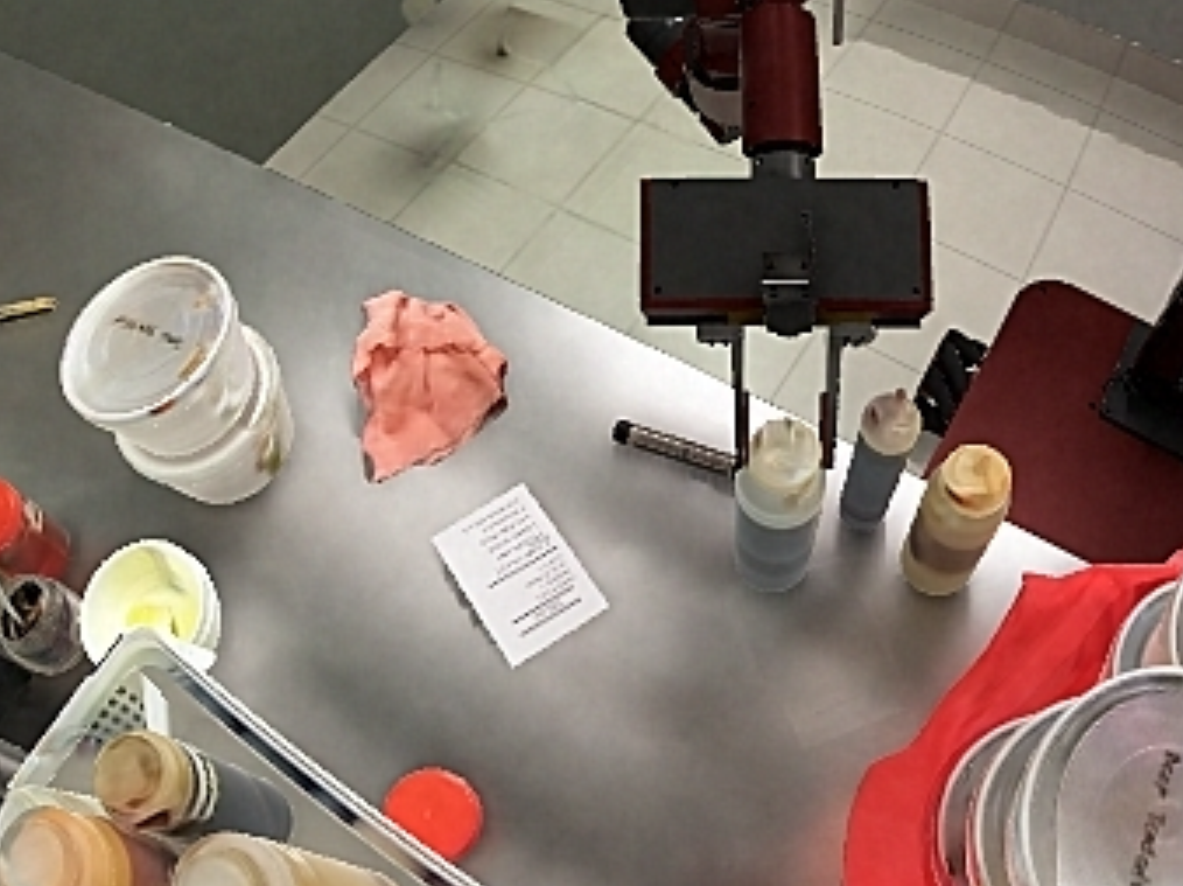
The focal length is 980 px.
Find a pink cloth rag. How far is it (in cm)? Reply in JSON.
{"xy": [432, 390], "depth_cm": 74.8}
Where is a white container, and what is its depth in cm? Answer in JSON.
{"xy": [117, 604], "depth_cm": 68.1}
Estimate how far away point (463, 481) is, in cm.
73.5
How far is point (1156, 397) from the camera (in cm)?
117.8
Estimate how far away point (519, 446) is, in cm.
74.5
